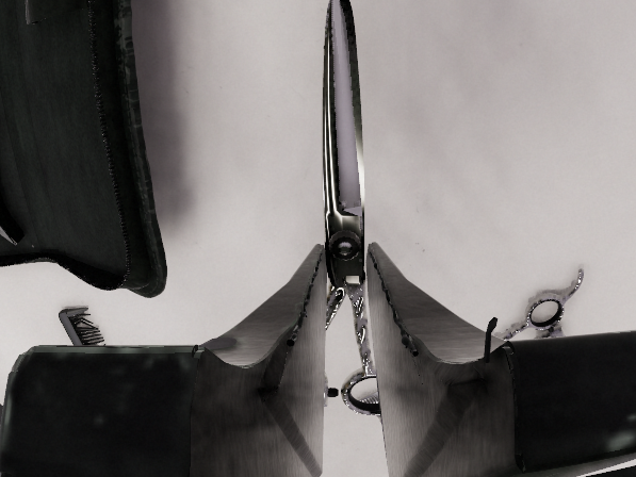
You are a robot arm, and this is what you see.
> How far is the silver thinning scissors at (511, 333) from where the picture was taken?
Approx. 0.256 metres
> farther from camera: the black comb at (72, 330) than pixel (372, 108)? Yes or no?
Yes
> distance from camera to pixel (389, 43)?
Approx. 0.187 metres
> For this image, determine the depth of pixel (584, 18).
Approx. 0.172 metres
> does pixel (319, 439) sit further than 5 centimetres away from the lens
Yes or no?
Yes
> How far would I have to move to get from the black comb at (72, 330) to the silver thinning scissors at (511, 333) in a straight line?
Approx. 0.278 metres
